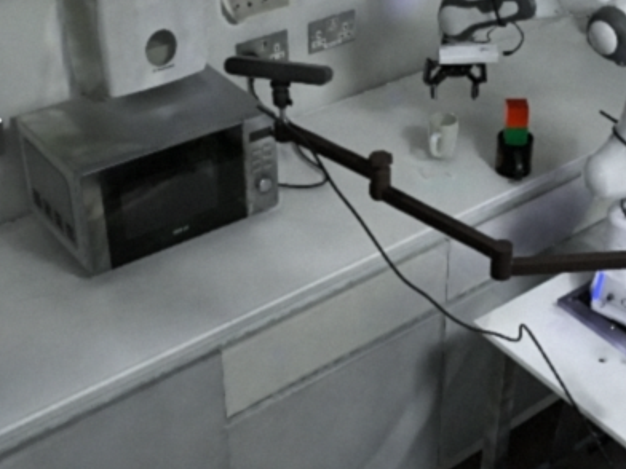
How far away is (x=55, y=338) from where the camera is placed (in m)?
2.377

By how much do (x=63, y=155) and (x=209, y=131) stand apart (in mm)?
286

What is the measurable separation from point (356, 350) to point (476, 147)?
59.0cm

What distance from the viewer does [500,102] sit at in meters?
3.099

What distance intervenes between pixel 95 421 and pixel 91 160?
498mm

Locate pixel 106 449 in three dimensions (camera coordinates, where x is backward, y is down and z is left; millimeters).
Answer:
(-2358, 399, 379)

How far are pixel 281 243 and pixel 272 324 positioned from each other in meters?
0.203

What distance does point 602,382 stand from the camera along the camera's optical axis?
8.014 feet

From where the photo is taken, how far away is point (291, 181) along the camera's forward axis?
2.811m

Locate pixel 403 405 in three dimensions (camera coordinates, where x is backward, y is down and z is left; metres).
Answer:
(-2.900, 0.409, -0.217)

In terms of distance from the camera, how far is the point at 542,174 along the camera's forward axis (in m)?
2.812

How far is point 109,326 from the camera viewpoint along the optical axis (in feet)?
7.883

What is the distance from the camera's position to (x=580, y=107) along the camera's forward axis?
3073 mm

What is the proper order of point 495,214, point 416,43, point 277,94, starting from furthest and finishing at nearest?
point 416,43 > point 495,214 > point 277,94

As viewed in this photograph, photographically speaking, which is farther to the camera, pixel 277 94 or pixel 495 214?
pixel 495 214

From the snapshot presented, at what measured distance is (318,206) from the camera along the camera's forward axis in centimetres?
272.2

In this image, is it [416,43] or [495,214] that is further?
[416,43]
